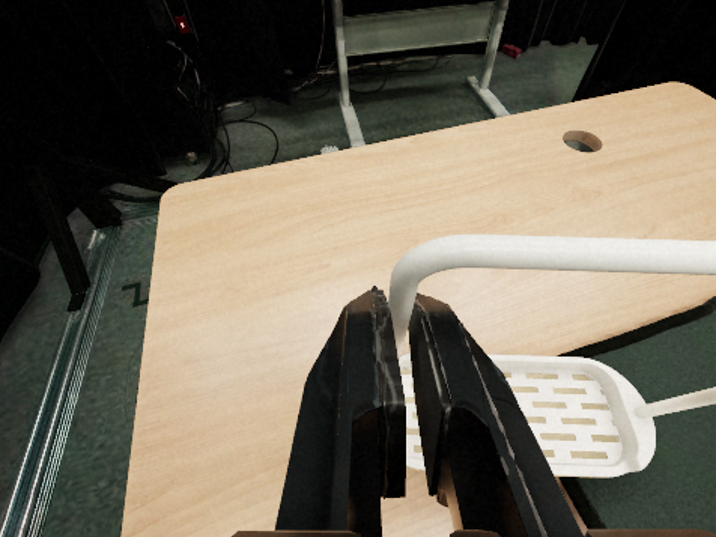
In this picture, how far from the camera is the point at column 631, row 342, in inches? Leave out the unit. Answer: 9.5
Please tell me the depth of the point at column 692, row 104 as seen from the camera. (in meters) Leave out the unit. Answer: 0.432
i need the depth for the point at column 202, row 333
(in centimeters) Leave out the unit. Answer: 28.6
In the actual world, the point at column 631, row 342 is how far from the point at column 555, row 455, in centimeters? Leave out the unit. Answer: 12.8
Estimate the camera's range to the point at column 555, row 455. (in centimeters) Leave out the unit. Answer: 18.3
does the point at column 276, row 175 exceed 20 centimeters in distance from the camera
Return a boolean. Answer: true
